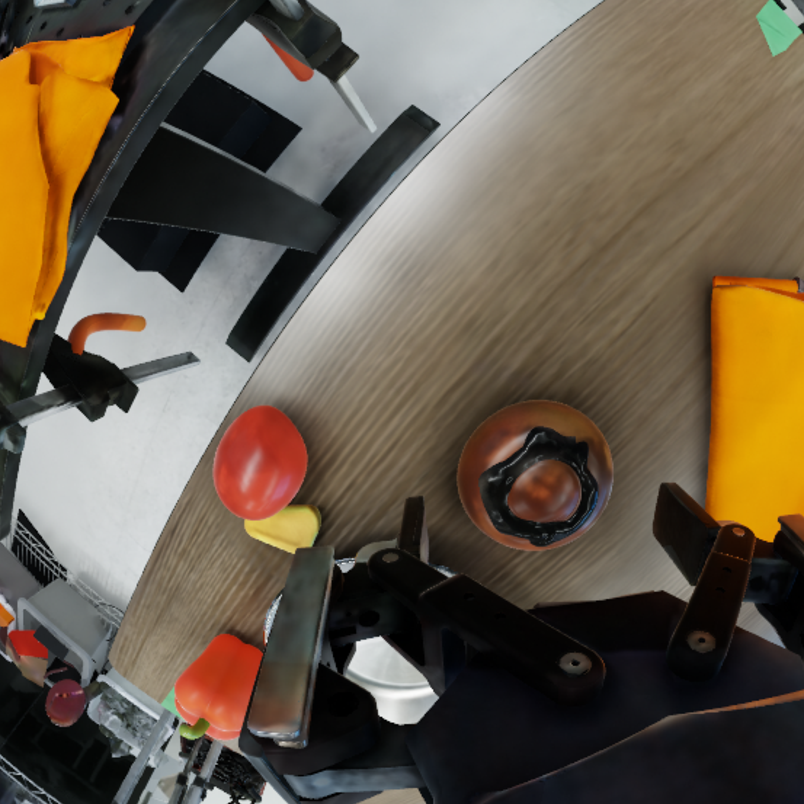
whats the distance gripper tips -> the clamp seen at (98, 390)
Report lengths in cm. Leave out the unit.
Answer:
28.6
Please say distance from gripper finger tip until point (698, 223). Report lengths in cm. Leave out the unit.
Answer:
13.9
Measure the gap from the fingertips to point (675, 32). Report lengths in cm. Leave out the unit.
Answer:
22.7
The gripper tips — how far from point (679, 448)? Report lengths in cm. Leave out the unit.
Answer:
7.9
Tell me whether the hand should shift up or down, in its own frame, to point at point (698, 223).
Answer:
up
